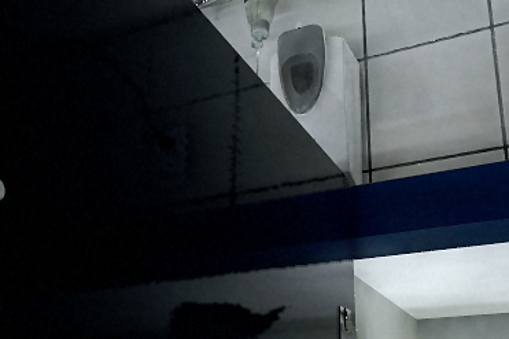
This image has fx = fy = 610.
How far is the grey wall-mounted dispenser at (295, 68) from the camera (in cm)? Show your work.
True size: about 7.5 cm
Opposite edges: (278, 68), (325, 68)
Size in the image = 325 - 278 = 47 px
Depth = focal length * true size / size in the image = 610 * 7.5 / 47 = 97.3 cm
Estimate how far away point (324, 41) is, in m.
0.93
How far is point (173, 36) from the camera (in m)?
0.31
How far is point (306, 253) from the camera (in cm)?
44.7
